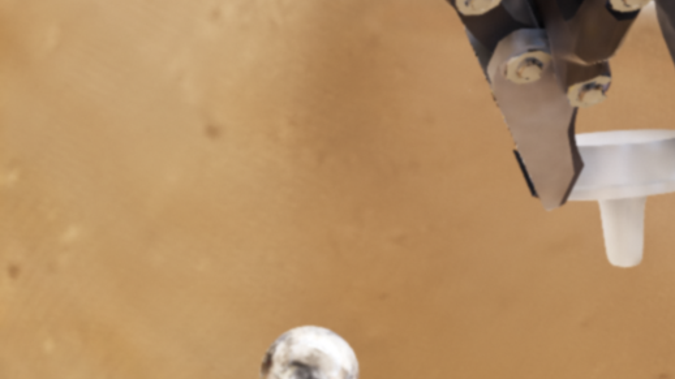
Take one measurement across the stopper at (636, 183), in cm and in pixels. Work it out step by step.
True size ≈ 2.6 cm
Edges: (636, 130), (636, 265)
Apparent size = 265 - 130 = 135 px
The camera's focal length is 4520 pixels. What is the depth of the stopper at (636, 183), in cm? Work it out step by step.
Depth = focal length · true size / apparent size = 4520 · 2.6 / 135 = 87.1 cm
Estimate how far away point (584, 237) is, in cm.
101.0
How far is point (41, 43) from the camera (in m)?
1.007
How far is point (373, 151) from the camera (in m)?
1.007
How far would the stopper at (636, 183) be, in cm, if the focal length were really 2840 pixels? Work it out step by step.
Depth = focal length · true size / apparent size = 2840 · 2.6 / 135 = 54.7 cm
